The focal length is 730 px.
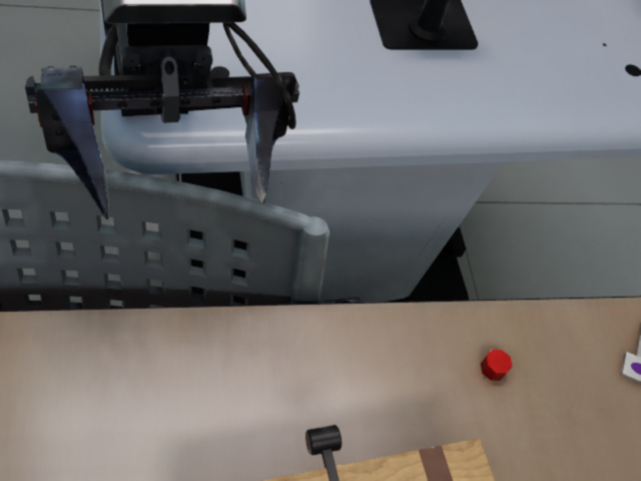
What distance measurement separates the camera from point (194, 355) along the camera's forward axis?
54.9 cm

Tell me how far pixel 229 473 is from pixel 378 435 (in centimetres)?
11.1

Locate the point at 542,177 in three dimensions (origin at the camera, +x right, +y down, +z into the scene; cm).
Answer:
(53.2, -15.0, 174.5)

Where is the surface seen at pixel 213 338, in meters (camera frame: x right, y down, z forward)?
(-0.082, 0.075, 0.560)

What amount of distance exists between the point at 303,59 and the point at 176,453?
427 mm

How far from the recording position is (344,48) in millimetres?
775

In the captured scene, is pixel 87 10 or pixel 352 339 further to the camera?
pixel 87 10

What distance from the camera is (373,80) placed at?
2.477 ft

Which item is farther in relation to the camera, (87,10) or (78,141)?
(87,10)

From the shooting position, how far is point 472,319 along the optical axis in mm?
604

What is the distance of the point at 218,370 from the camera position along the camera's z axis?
1.789 ft

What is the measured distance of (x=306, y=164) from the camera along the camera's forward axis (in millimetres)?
721

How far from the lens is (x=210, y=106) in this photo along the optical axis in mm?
494

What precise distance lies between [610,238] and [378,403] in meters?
1.284

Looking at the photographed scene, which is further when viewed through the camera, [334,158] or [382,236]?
[382,236]

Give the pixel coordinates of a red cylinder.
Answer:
(493, 368)

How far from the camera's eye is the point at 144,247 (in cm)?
59.8

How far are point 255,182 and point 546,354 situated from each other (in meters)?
0.295
